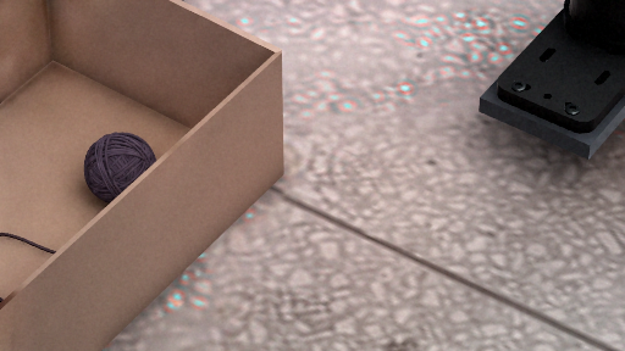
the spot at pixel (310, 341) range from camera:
1.4 m
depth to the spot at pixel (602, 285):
1.4 m
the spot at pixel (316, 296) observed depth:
1.4 m
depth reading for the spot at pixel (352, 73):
1.6 m
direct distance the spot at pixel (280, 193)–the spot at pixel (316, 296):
0.1 m
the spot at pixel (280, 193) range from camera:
1.5 m
